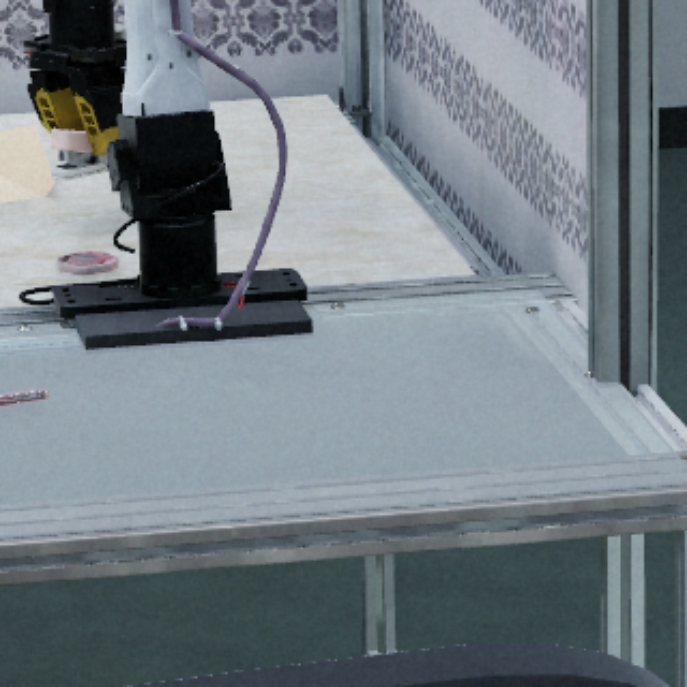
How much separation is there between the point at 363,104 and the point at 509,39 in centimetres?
57.3

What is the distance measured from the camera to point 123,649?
498.1 cm

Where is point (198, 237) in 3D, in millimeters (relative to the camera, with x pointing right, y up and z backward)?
(-115, 85, -3426)

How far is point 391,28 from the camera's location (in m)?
4.201

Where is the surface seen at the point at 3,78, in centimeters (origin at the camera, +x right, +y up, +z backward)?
(-33.2, 25.9, -420.5)

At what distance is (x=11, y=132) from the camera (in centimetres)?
396.8

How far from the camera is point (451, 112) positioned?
12.959 feet

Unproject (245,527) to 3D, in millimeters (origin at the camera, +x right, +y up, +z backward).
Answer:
(-67, -126, -2944)

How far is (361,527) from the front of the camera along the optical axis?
2.960 metres

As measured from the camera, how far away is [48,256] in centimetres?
364.5

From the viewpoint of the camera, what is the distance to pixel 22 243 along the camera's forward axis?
3689 mm

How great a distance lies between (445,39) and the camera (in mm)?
3958

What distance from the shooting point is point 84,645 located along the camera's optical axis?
4.998 m
